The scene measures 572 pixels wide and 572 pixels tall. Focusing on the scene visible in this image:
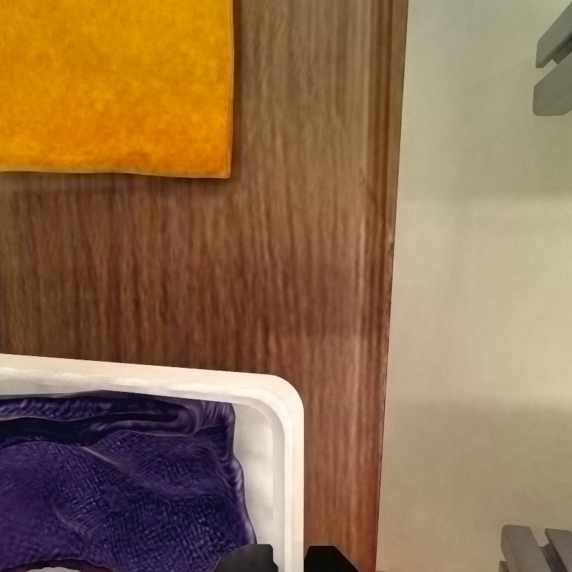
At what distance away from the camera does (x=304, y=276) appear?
0.18m

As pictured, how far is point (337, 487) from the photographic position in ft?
0.60

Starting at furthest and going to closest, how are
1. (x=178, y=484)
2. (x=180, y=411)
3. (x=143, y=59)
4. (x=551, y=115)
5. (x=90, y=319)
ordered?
1. (x=551, y=115)
2. (x=90, y=319)
3. (x=143, y=59)
4. (x=178, y=484)
5. (x=180, y=411)

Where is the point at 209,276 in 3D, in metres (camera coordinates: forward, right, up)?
(0.183, -0.027, 0.003)

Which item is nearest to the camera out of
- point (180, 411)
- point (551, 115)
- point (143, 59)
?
point (180, 411)

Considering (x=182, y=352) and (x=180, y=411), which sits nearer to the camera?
(x=180, y=411)

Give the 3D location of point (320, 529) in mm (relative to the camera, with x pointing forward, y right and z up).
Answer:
(187, 13, -90)

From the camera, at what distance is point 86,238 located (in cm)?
18.9

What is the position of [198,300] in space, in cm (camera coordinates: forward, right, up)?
(18.4, -3.1, -0.5)

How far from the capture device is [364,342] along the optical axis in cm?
17.5

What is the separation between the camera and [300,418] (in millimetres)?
90

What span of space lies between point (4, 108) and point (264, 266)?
106 mm

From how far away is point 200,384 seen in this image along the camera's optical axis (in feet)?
0.29

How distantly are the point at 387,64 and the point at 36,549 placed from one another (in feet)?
0.62

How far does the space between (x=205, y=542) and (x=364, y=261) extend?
10.0 centimetres

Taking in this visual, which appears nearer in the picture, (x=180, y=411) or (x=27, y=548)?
(x=180, y=411)

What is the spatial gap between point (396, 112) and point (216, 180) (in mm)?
63

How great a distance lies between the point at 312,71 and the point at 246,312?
0.272 ft

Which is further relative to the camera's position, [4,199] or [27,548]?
[4,199]

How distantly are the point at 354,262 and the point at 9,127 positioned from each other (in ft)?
0.42

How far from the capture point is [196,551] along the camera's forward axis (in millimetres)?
150

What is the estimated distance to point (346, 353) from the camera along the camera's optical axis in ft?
0.58

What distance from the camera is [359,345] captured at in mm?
176
